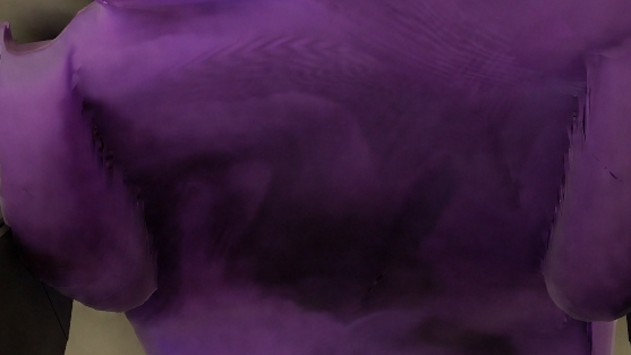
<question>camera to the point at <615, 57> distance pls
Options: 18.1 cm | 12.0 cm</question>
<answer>12.0 cm</answer>
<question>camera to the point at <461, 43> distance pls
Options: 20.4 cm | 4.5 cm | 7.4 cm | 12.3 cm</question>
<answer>12.3 cm</answer>
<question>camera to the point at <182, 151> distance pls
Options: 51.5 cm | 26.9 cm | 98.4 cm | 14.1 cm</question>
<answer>14.1 cm</answer>
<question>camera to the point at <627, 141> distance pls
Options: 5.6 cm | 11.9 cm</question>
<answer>11.9 cm</answer>
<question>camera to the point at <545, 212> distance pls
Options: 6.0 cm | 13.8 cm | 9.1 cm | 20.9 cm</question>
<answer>13.8 cm</answer>
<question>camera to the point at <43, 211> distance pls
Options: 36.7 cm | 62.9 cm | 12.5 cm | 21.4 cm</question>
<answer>12.5 cm</answer>
